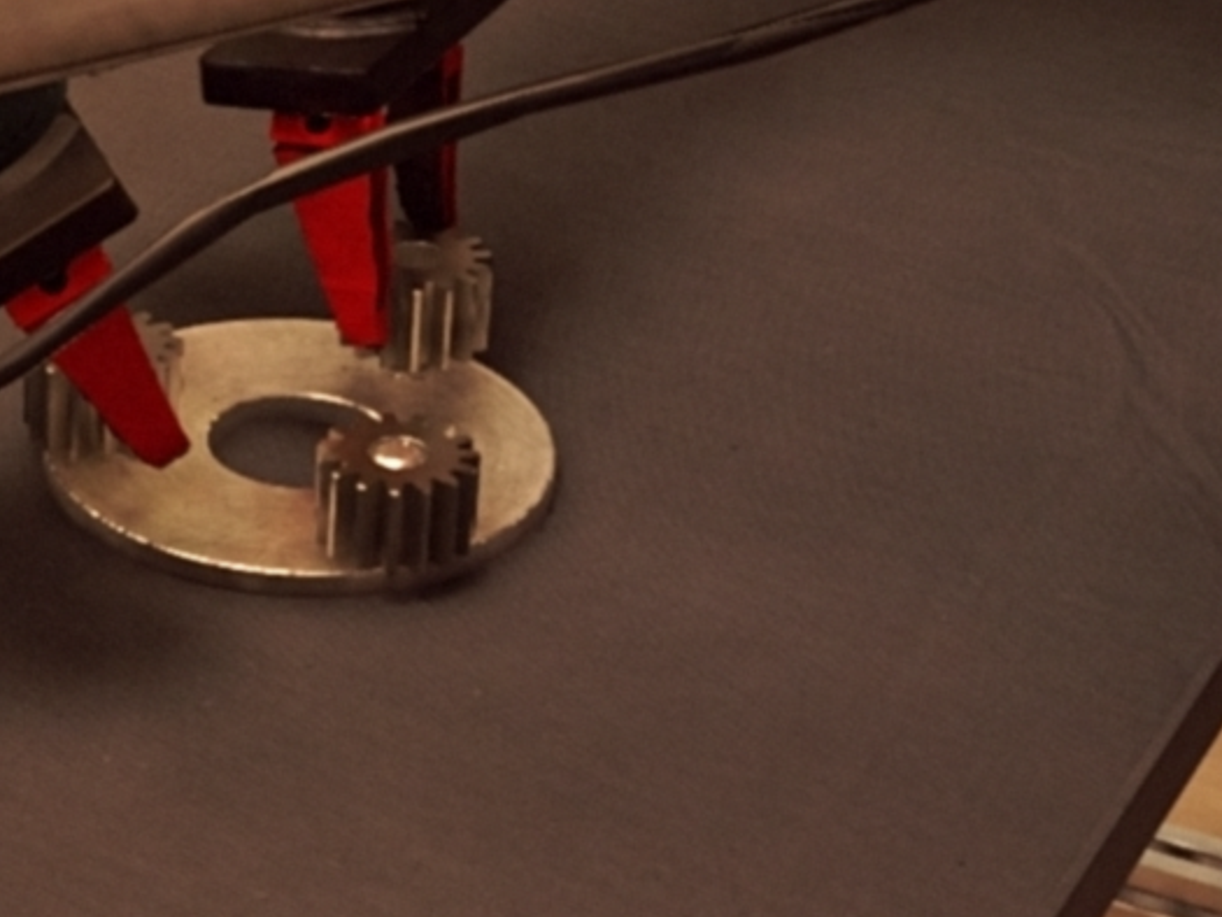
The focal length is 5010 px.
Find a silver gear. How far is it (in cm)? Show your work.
Pixel: (382, 503)
Edges: (314, 489), (476, 500)
Size in pixels = √((476 - 314)² + (500 - 489)²) = 162 px
Actual size ≈ 4.2 cm
Depth = focal length × actual size / size in pixels = 5010 × 4.2 / 162 = 129.9 cm
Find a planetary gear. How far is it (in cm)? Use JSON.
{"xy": [441, 271], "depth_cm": 137.0}
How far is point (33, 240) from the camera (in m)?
1.180
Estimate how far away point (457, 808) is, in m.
1.220
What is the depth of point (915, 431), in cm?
140.2
